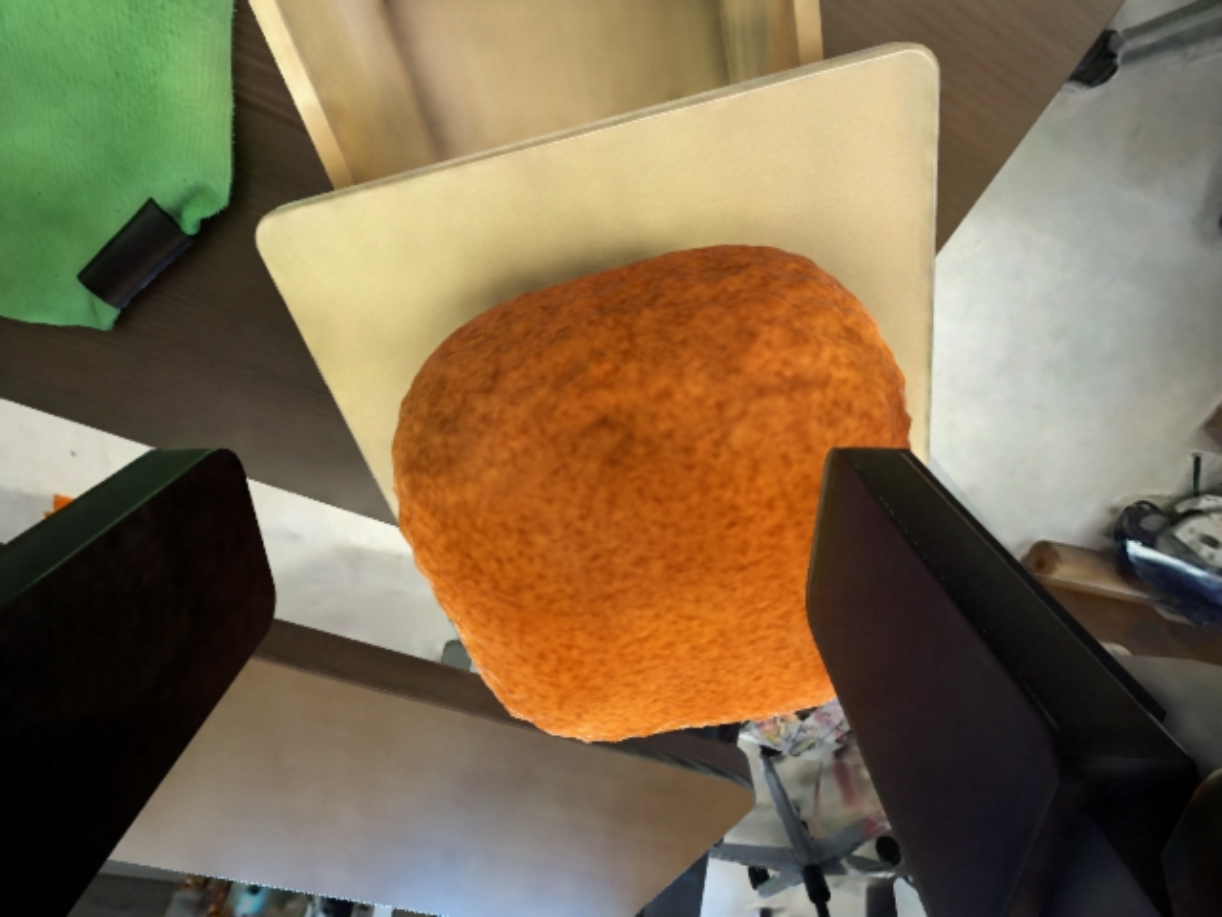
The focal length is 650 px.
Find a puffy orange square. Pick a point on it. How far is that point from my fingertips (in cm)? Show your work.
Where the fingertips would meet: pixel (539, 505), depth ≈ 7.3 cm
Puffy orange square: pixel (579, 467), depth ≈ 10.1 cm
Ahead = object depth − fingertip depth = 10.1 − 7.3 = 2.8 cm
Right of the fingertips ≈ 0.3 cm
Down from the fingertips ≈ -0.4 cm
Distance = √(ahead² + right² + down²) = √(2.8² + 0.3² + (-0.4)²) = 2.8 cm
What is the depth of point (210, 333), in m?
0.27
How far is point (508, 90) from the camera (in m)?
0.22
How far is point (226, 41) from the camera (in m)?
0.21
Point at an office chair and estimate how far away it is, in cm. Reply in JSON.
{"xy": [808, 853], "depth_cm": 168.0}
